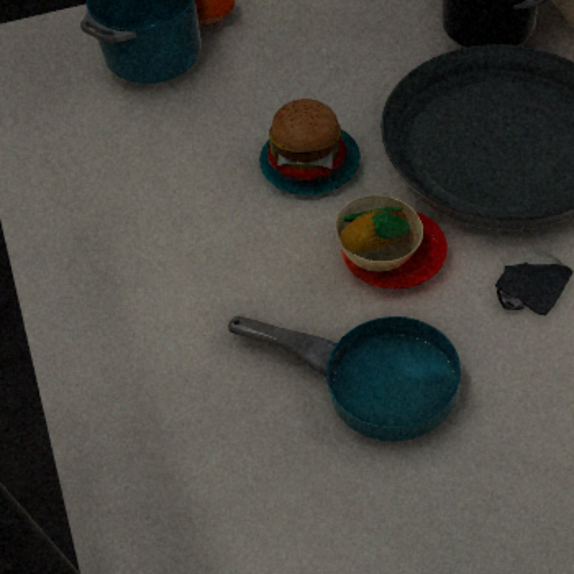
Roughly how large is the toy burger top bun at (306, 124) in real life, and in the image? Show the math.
Actual span ≈ 6.3 cm
Edges: (272, 124), (337, 124)
Span in the image = 337 - 272 = 65 px
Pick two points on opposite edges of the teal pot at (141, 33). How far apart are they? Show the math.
Actual span ≈ 12.2 cm
Edges: (80, 25), (198, 19)
Span in the image = √((198 - 80)² + (25 - 19)²) = 118 px
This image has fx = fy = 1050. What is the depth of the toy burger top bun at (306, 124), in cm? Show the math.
Distance from the camera = focal length × actual span / span in the image = 1050 × 6.3 / 65 = 101.8 cm
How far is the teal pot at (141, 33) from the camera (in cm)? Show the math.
Distance from the camera = focal length × actual span / span in the image = 1050 × 12.2 / 118 = 108.6 cm
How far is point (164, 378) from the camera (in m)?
0.92
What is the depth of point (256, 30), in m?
1.21
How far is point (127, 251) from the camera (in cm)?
100.6
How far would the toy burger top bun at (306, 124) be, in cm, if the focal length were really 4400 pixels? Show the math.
Distance from the camera = focal length × actual span / span in the image = 4400 × 6.3 / 65 = 426.5 cm
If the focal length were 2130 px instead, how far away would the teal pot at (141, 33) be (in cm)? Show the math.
Distance from the camera = focal length × actual span / span in the image = 2130 × 12.2 / 118 = 220.2 cm
